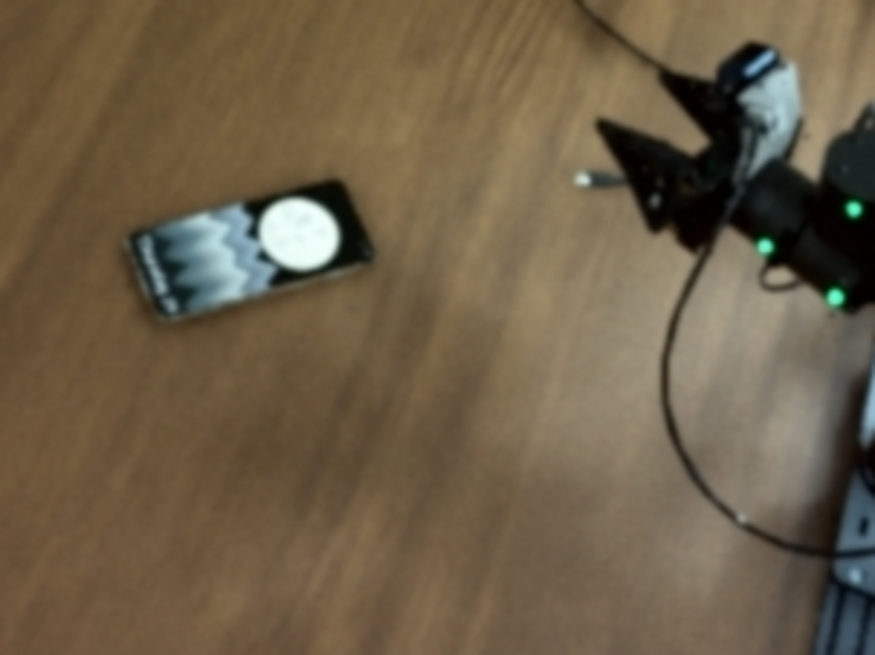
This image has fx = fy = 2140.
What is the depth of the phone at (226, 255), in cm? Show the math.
Real span ≈ 16.6 cm
Edges: (139, 280), (361, 217)
Apparent span = sqrt((361 - 139)^2 + (280 - 217)^2) = 231 px
Depth = focal length * real span / apparent span = 2140 * 16.6 / 231 = 153.8 cm
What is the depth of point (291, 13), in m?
1.613
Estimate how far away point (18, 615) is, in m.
1.318
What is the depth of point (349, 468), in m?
1.429
